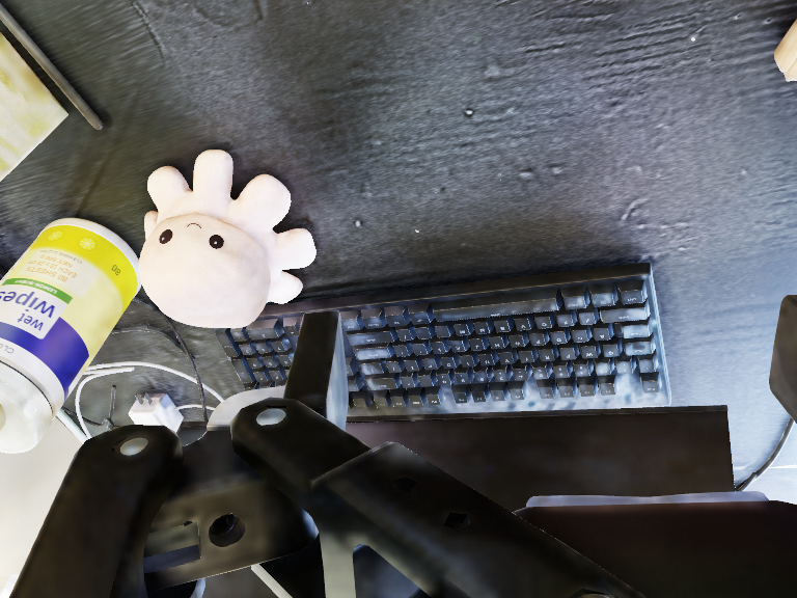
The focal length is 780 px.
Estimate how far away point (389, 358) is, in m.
0.78
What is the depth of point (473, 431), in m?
0.70
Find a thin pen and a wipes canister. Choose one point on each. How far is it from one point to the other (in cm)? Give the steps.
Thin pen: at (70, 94), depth ≈ 66.7 cm
Wipes canister: at (79, 271), depth ≈ 73.2 cm
Offset across the image ≈ 14.9 cm
Depth offset = 73.2 - 66.7 = 6.5 cm
Distance = √(offset across the image² + depth offset²) = √(14.9² + 6.5²) = 16.3 cm
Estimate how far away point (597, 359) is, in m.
0.71
